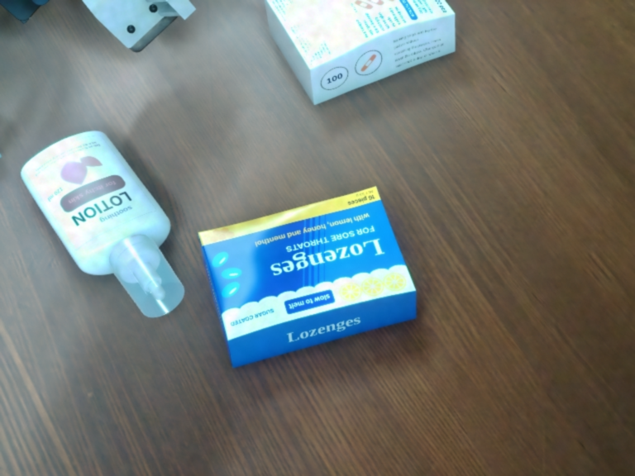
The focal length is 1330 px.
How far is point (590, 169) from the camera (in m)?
0.847
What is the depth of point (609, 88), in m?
0.885
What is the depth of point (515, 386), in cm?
75.8
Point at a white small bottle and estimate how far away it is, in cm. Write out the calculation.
Position in the image: (116, 208)
Endpoints: (54, 229), (136, 175)
Span in the image = sqrt((136 - 54)^2 + (229 - 175)^2) = 98 px
Physical span: about 6.2 cm
Distance = focal length * physical span / span in the image = 1330 * 6.2 / 98 = 84.1 cm
